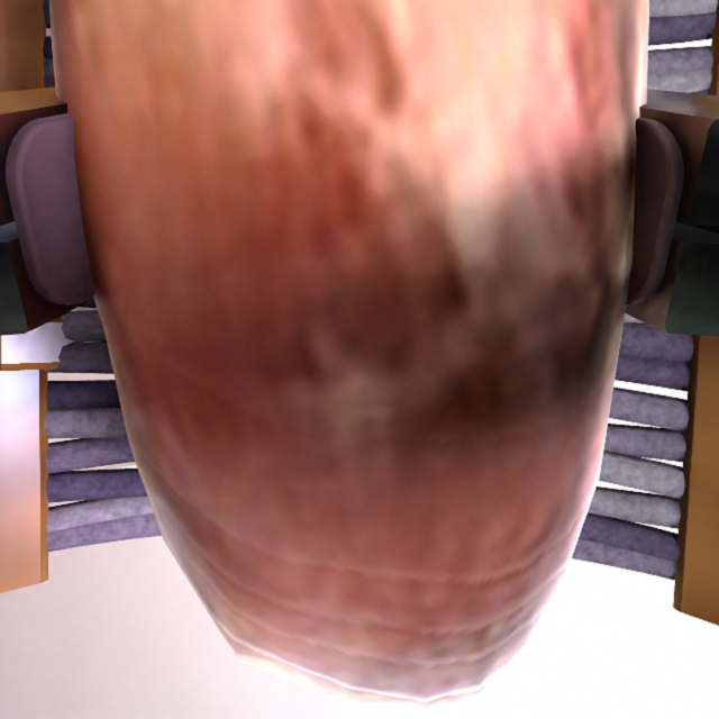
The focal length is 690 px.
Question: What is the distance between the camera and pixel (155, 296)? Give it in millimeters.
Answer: About 102mm

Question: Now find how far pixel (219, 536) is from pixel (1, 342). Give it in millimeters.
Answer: About 128mm

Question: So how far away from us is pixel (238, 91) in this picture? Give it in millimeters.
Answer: About 93mm

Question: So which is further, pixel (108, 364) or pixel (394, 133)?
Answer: Pixel (108, 364)

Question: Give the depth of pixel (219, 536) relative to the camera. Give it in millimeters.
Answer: About 107mm

